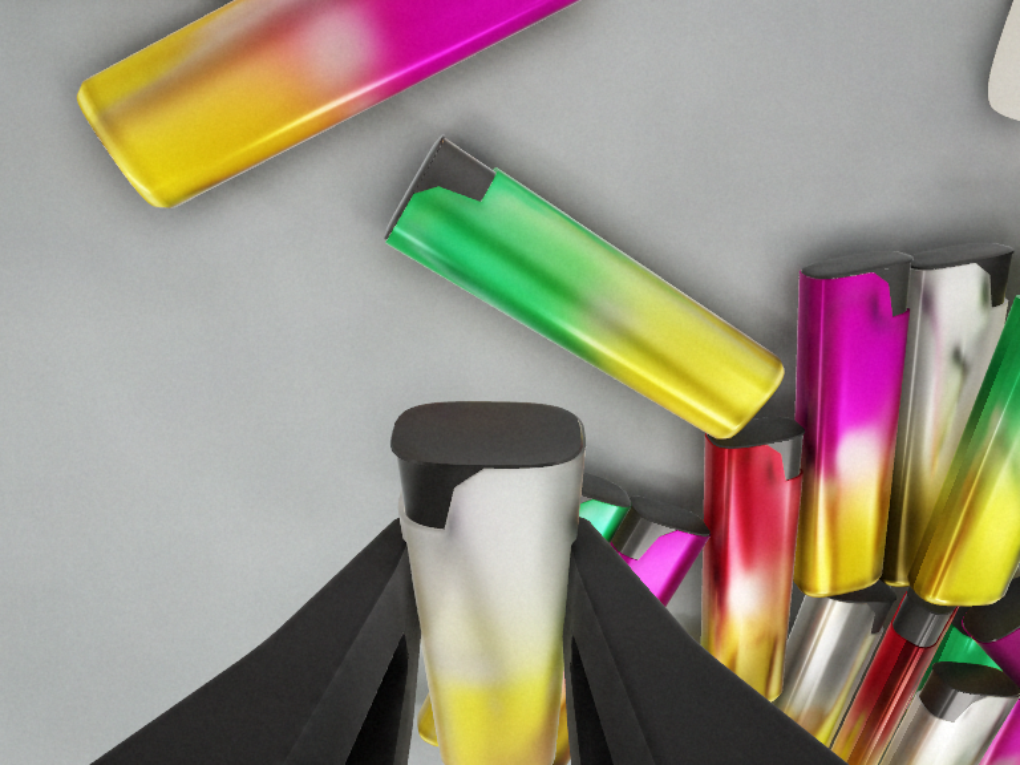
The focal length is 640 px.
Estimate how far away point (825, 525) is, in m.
0.144
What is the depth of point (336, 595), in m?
0.061
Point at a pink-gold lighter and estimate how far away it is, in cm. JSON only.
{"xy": [871, 294], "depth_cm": 12.1}
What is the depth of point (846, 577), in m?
0.151
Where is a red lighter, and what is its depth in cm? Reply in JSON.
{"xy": [887, 674], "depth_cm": 16.0}
